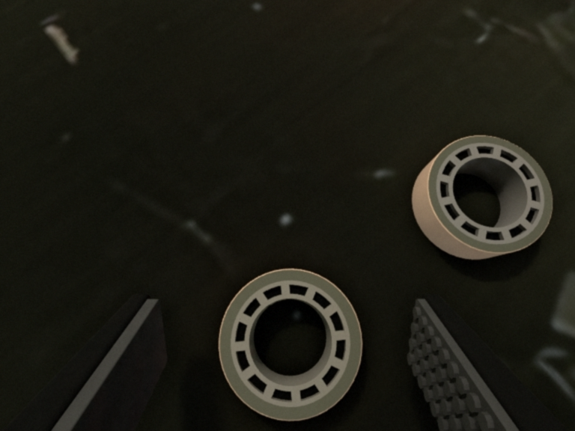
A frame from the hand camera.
distance from the tape roll near (307, 390) to point (491, 234)? Measure in inches.
=> 3.1
Let me know the depth of point (94, 303). Measure in inches.
=> 4.8
Tell me how far into the scene the tape roll near (307, 390) sits, measured from the camera. Measure in inches.
=> 4.1
Please tell me the depth of point (359, 103) as seen from the camera. Measure in inches.
=> 5.7
Please report the distance between the lens and point (69, 370). Measure in inches.
=> 2.5
Measure how much further back point (556, 150) is relative to point (491, 234). Measure in inches.
=> 0.9
